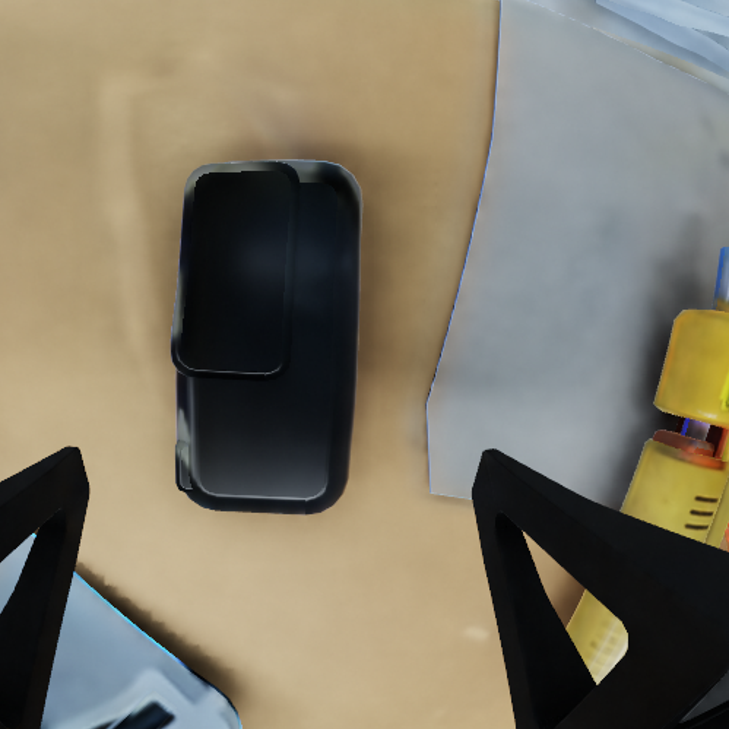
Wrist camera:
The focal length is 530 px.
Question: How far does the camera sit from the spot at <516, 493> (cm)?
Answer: ~10.0 centimeters.

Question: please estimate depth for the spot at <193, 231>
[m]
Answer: ~0.143 meters.

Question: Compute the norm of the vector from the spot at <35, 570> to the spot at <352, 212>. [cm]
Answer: ~12.4 centimeters.

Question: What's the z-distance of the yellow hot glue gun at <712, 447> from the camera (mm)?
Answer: ~170 millimeters.

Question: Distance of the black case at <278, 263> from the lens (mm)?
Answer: ~148 millimeters.

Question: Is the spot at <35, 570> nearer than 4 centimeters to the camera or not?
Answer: No.

